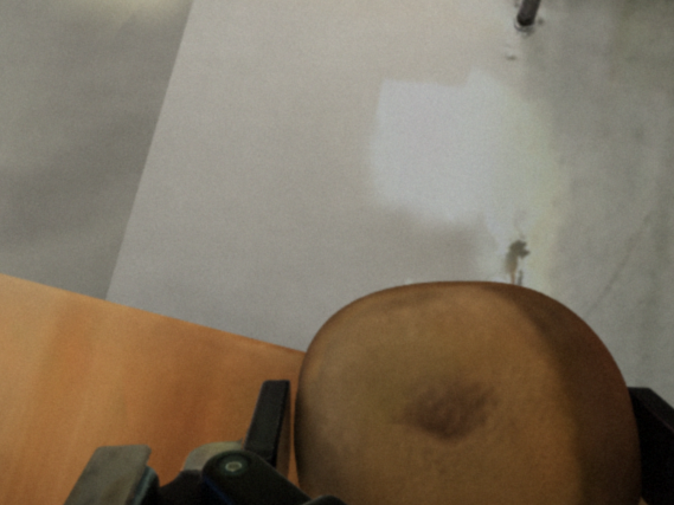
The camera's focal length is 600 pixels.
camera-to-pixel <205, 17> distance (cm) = 89.0
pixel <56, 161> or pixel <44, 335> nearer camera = pixel <44, 335>
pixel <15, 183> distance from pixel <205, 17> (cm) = 36.6
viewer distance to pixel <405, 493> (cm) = 12.6
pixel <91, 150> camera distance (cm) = 86.0
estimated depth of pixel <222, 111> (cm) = 85.2
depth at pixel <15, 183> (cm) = 86.1
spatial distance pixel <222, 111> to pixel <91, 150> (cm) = 19.6
